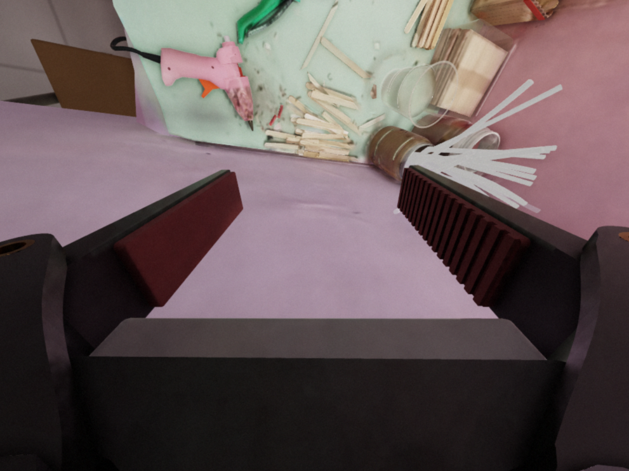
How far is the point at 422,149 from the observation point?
1.442 feet

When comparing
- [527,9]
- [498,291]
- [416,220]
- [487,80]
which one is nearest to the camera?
[498,291]

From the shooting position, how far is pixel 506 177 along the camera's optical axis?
0.339m

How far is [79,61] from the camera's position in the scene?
51.1 centimetres

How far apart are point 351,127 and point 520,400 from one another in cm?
49.2

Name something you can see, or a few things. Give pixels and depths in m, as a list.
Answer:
- thin stick [352, 66]: 0.371 m
- green pruning shears [271, 7]: 0.285 m
- pink hot glue gun [223, 72]: 0.301 m
- white glue sticks [480, 158]: 0.312 m
- brown cylinder [393, 154]: 0.407 m

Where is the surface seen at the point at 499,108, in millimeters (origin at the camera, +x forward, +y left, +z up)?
(258, -236, 163)

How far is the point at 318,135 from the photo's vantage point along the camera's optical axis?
0.423 metres

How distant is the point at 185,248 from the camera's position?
0.067m

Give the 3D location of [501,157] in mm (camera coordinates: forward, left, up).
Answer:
(288, -265, 111)

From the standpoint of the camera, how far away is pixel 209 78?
0.302 m

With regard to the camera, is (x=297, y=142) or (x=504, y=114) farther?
(x=297, y=142)

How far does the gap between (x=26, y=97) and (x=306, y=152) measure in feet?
2.160

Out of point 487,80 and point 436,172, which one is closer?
point 436,172

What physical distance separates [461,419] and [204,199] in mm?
87

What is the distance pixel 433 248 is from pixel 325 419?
7.4 centimetres

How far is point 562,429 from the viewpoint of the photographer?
0.014 m

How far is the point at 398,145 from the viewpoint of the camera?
0.401 meters
